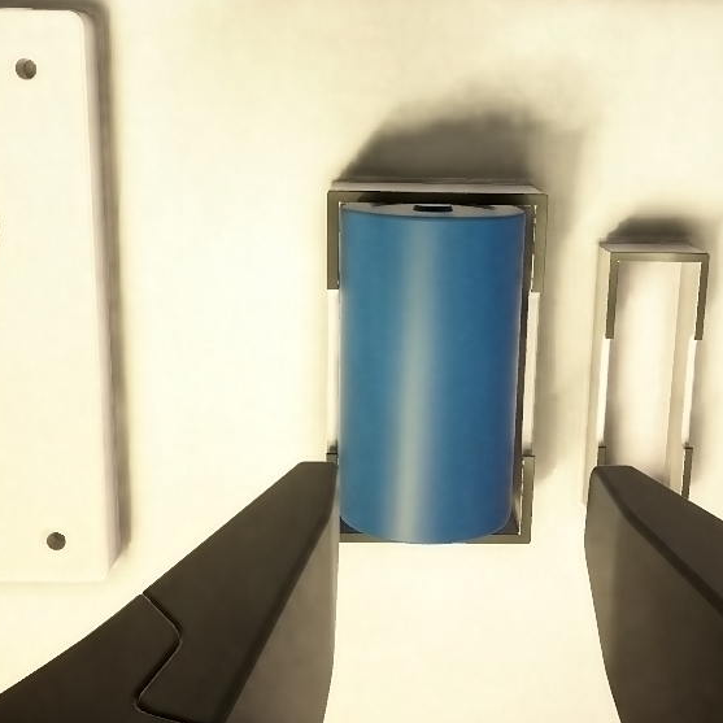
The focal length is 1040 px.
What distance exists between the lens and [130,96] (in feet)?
0.65

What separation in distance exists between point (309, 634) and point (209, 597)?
0.045 feet

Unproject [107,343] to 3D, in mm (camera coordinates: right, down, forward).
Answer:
(-50, -4, 206)

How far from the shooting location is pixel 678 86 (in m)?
0.20

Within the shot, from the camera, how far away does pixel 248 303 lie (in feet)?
0.68

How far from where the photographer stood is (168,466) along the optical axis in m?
0.21

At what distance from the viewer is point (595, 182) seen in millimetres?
200

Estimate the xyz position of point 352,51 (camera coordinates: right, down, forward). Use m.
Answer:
(-0.002, -0.058, 0.195)

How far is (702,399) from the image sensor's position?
21.1 cm

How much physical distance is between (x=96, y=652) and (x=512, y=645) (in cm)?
16.9

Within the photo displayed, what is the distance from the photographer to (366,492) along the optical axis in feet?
0.61

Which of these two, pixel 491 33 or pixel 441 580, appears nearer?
pixel 491 33

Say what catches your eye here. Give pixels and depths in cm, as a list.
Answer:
- large blue cylinder (403, 418): 17.9 cm

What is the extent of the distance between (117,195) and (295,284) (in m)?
0.04

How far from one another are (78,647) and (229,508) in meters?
0.15

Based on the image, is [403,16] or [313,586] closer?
[313,586]

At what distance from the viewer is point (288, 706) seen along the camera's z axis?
3.15 inches

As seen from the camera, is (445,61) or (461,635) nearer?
(445,61)
